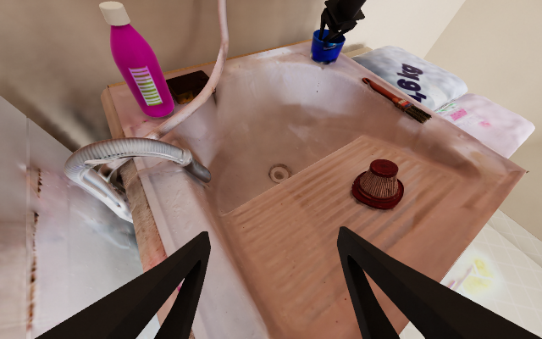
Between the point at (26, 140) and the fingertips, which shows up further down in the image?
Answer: The fingertips
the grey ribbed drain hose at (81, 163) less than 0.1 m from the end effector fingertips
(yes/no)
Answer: No
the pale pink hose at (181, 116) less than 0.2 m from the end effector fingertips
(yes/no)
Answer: No
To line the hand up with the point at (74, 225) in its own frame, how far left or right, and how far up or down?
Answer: Left: 0.318 m, down: 0.128 m
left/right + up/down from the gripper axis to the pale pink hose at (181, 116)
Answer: Left: 0.164 m, up: 0.023 m
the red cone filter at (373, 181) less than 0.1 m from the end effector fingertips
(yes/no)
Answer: No
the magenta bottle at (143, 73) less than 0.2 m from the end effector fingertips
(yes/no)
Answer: No
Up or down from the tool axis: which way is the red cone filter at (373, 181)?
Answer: Down
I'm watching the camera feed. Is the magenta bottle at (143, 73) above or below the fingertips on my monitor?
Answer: Above
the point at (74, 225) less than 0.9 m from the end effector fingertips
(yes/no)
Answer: Yes
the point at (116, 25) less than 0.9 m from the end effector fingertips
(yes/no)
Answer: Yes
